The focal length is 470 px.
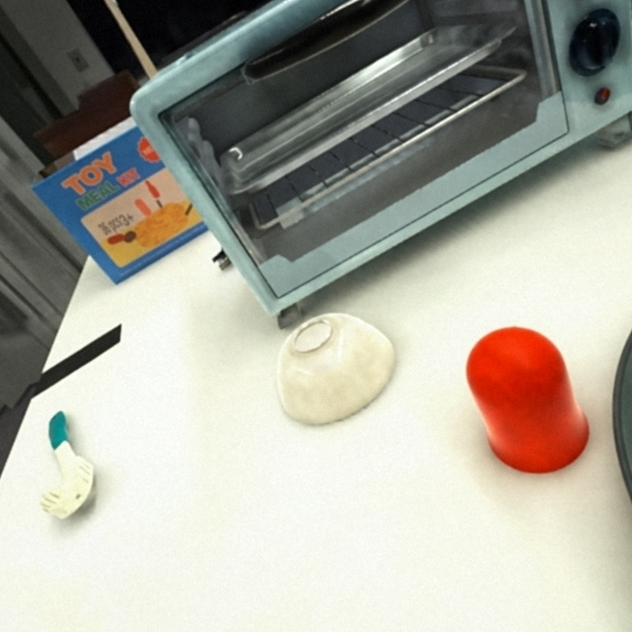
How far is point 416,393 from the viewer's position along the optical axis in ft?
0.904

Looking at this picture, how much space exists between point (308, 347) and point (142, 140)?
1.458 feet

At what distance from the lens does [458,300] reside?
1.044 ft

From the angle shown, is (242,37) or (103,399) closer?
(242,37)

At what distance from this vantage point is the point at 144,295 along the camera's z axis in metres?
0.601

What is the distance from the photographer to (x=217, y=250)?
60.0cm

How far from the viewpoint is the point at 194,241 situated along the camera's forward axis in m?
0.669

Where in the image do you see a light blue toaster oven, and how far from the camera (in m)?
(294, 196), 0.320 m

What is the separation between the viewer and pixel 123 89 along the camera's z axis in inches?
28.52

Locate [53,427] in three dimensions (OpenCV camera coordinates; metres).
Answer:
(-0.236, 0.100, 0.431)

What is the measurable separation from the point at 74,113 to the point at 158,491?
64.8 cm

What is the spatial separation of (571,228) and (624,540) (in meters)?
0.212

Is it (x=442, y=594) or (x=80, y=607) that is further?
(x=80, y=607)

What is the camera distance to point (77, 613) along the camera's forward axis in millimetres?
272

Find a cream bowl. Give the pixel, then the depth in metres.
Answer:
(319, 391), 0.283 metres

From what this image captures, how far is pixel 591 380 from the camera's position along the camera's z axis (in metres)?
0.230

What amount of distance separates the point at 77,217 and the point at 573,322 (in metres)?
0.598

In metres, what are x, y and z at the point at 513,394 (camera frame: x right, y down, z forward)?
(0.077, 0.031, 0.184)

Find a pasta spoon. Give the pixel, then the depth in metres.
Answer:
(74, 466), 0.371 metres

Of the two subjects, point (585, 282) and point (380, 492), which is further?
point (585, 282)
